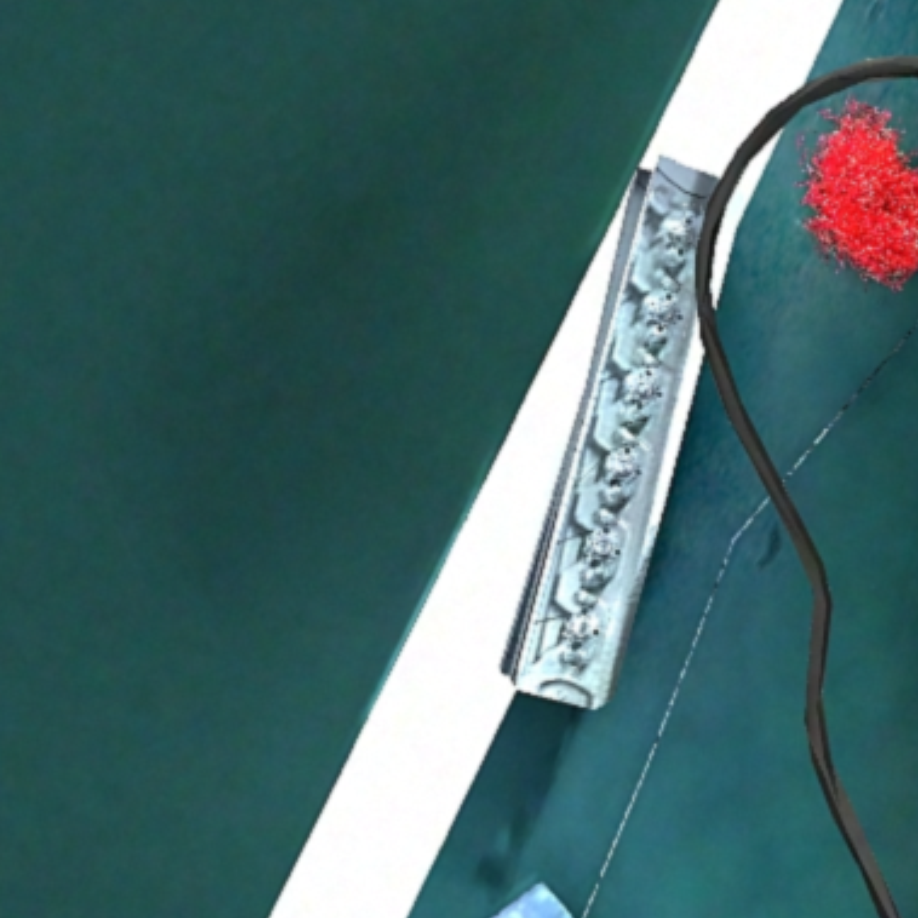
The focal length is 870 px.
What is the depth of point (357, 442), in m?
0.353
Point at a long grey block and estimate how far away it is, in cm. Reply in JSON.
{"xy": [640, 396], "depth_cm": 31.5}
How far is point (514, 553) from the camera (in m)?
0.359
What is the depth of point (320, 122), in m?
0.357
